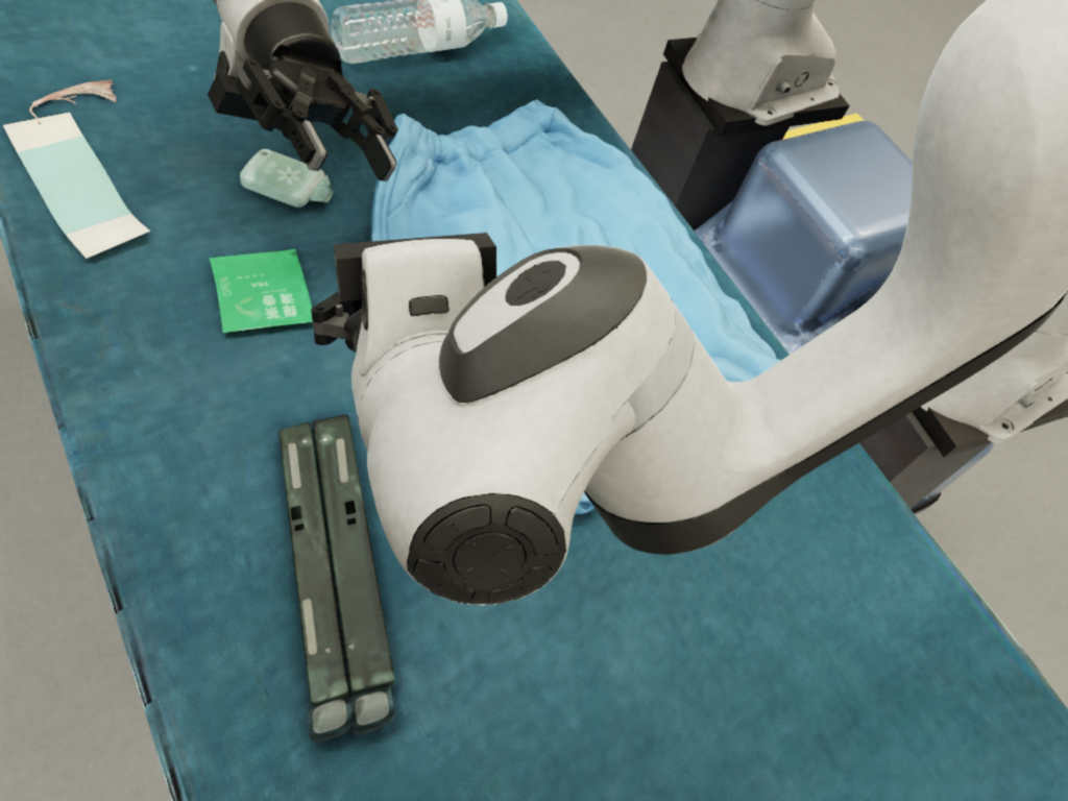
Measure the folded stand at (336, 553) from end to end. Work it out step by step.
True size ≈ 27.0 cm
Opposite edges: (323, 419), (354, 734)
Size in pixels = sqrt((354 - 323)^2 + (734 - 419)^2) = 317 px
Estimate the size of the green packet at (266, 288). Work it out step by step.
True size ≈ 8.3 cm
Opposite edges: (218, 295), (305, 284)
Size in pixels = sqrt((305 - 218)^2 + (295 - 284)^2) = 88 px
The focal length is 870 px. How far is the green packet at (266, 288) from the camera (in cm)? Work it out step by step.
Depth = focal length * true size / size in pixels = 870 * 8.3 / 88 = 82.1 cm
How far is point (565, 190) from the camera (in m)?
0.989
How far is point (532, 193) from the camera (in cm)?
97.6
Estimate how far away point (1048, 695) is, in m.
0.777
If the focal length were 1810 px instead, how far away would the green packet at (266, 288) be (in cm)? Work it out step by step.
Depth = focal length * true size / size in pixels = 1810 * 8.3 / 88 = 170.7 cm
